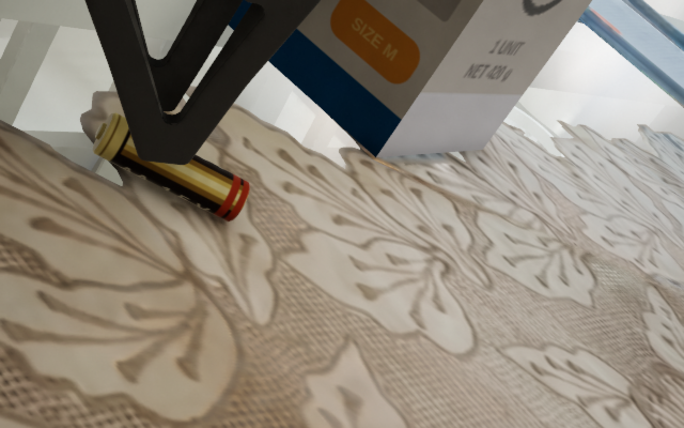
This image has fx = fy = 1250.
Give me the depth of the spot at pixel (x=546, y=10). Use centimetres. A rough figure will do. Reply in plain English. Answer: 55cm from the camera.
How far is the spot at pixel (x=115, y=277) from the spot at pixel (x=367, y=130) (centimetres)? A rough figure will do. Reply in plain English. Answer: About 20cm.
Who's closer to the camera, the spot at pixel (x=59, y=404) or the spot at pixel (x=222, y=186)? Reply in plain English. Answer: Should be the spot at pixel (x=59, y=404).
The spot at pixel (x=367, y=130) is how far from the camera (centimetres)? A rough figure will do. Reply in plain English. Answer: It's about 52cm away.
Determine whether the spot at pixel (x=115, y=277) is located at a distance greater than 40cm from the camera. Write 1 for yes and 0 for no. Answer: 0
